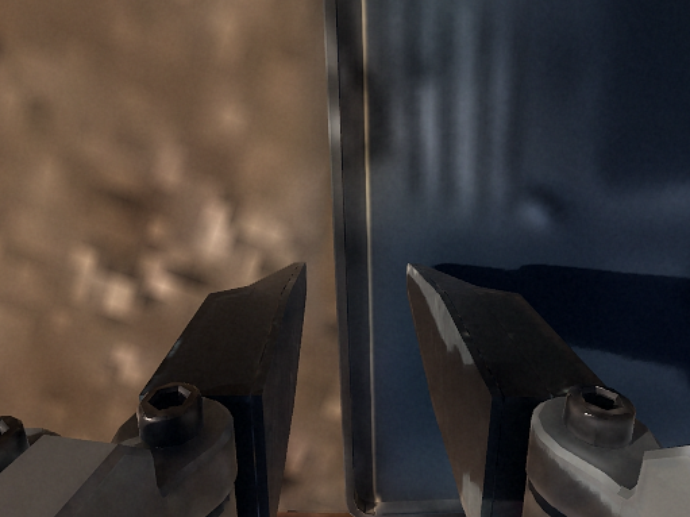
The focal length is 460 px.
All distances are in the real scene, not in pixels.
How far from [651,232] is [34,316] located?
180 mm

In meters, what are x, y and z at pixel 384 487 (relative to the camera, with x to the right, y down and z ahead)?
(0.013, 0.076, 0.156)

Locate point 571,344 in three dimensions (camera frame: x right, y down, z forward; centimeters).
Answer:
(6.8, 2.6, 14.0)

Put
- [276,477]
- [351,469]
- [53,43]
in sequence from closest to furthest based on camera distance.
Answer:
1. [276,477]
2. [53,43]
3. [351,469]

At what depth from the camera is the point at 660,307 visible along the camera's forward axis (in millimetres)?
137

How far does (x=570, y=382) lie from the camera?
4.9 cm

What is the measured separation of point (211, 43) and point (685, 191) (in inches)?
5.23

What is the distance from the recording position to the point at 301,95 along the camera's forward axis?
0.387ft

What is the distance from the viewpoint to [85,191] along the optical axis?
0.125m

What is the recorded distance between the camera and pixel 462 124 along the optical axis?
4.68 inches

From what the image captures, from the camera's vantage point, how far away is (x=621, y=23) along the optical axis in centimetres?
11.2

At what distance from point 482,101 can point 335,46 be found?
1.59 inches

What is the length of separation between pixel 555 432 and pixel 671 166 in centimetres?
11.6

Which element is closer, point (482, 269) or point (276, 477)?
point (276, 477)

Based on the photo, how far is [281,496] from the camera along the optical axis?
15.9 centimetres

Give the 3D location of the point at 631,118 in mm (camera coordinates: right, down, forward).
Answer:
(75, -37, 119)

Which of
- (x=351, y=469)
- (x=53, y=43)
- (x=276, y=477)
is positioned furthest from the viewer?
(x=351, y=469)

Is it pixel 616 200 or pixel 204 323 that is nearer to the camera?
pixel 204 323

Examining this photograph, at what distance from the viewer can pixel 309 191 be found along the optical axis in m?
0.126

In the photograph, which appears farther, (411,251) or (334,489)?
(334,489)

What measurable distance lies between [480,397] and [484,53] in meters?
0.094

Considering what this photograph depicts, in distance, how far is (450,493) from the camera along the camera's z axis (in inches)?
6.19

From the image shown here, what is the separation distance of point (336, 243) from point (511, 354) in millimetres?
74
